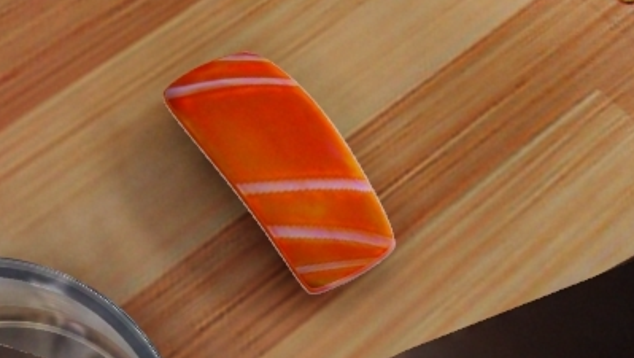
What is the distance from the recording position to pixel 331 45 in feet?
0.756

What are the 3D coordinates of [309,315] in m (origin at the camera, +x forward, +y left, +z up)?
(0.198, 0.002, -0.033)

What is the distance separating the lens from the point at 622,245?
0.689 feet

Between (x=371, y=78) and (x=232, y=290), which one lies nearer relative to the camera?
(x=232, y=290)

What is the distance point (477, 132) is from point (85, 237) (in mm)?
106

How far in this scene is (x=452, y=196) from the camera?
0.699ft

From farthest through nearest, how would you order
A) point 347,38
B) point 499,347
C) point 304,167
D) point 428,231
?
point 347,38
point 428,231
point 304,167
point 499,347

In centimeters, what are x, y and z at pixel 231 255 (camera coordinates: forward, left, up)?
(20.4, 2.1, -1.9)

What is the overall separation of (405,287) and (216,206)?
51 millimetres

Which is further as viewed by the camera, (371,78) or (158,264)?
(371,78)

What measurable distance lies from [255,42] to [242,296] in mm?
74

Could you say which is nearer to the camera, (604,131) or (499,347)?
(499,347)

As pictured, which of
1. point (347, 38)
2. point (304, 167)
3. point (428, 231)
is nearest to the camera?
point (304, 167)

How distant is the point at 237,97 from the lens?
0.195 metres

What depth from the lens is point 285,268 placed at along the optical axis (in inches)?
7.99

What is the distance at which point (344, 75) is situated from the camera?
0.743ft

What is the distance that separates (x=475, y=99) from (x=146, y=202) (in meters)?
0.092

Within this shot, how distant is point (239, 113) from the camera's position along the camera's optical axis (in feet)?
0.631

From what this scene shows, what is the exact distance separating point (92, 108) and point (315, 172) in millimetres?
70

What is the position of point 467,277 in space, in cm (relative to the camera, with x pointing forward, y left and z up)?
(20.4, -3.7, -2.4)

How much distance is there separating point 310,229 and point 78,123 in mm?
74

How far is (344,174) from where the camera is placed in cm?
19.0

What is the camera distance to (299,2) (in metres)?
0.236
